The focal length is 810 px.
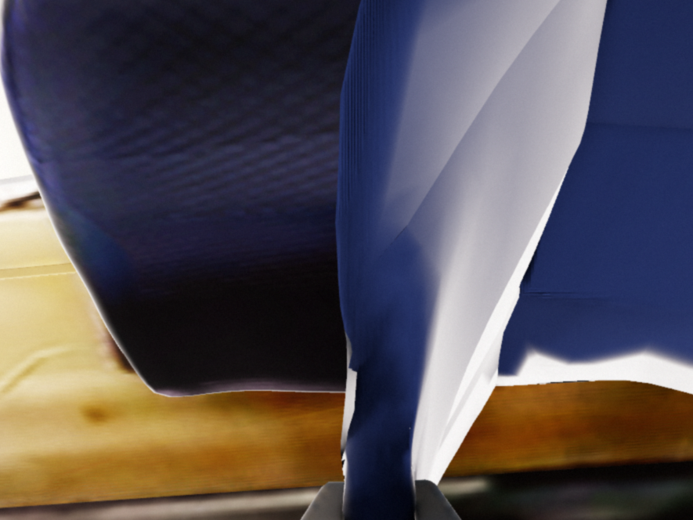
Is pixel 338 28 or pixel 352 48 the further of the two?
pixel 338 28

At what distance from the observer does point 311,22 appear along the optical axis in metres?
0.396

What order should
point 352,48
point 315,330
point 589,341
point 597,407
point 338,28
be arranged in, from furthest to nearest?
point 597,407
point 315,330
point 338,28
point 589,341
point 352,48

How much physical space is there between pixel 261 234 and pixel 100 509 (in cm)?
64.7

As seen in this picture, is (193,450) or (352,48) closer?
(352,48)

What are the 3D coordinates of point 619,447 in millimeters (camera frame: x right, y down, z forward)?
(296, 204, 875)

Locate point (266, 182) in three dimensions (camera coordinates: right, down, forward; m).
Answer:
(-0.047, -0.045, 0.476)

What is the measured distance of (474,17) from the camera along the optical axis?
0.298ft

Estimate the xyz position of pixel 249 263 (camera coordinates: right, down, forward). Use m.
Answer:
(-0.064, 0.002, 0.534)

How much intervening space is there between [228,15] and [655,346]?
0.830ft

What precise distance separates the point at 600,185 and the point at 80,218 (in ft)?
1.208

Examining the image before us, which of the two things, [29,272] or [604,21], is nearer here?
[604,21]

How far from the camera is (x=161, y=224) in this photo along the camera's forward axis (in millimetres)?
504

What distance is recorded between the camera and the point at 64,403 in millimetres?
801

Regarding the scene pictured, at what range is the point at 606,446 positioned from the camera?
2.867 ft

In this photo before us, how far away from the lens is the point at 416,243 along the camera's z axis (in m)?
0.099

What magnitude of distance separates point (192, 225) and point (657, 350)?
321 mm

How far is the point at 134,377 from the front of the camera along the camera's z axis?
2.512ft

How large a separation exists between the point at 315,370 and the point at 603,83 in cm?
46.8

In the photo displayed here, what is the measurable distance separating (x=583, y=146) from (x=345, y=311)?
0.135 meters

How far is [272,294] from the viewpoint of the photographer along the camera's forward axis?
0.561 m

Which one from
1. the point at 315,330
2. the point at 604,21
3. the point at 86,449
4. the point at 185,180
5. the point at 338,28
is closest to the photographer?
the point at 604,21

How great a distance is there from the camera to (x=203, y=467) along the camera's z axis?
90.7cm
